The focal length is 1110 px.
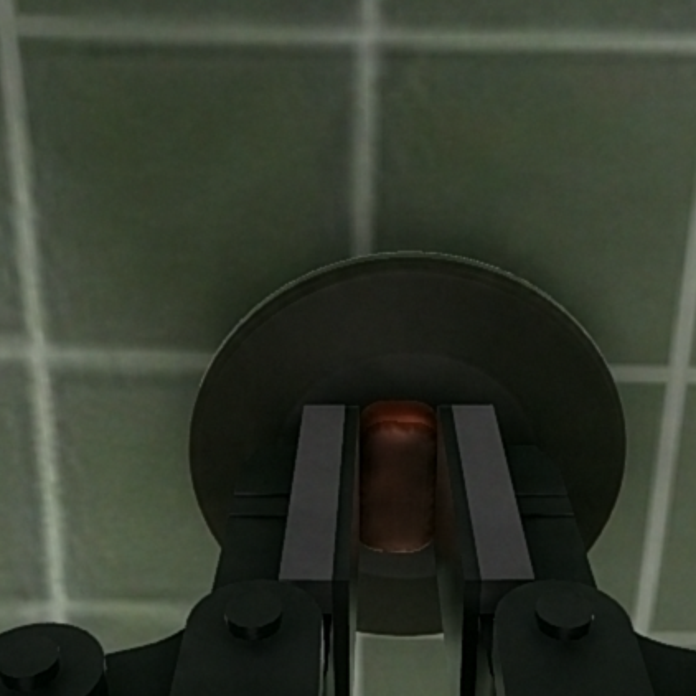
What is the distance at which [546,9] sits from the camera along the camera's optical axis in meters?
0.144

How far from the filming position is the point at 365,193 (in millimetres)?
156

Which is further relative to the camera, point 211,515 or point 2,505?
point 2,505

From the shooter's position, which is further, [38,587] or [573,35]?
[38,587]

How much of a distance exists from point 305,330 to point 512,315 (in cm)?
2.6

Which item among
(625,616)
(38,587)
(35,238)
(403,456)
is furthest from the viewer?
(38,587)

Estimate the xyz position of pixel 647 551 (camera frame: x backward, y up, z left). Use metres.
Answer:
(-0.181, -0.033, -0.049)

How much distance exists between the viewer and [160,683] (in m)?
0.098

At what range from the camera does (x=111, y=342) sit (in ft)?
0.547

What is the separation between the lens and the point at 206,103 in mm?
151

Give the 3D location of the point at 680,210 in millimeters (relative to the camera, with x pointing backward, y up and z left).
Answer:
(-156, 20, -47)

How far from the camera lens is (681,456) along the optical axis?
0.567ft

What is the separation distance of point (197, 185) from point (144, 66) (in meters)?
0.018

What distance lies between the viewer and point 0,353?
16.8cm

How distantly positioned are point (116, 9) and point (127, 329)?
46mm

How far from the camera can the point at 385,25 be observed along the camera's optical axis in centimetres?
14.6

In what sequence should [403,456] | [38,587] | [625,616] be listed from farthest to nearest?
[38,587]
[403,456]
[625,616]

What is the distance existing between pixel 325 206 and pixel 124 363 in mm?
40

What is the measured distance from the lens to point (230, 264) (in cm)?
16.1

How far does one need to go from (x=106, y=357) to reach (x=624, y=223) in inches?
3.11

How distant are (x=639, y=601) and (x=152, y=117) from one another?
0.111 metres

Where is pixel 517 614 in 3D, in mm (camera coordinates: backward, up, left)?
(-98, -24, -15)
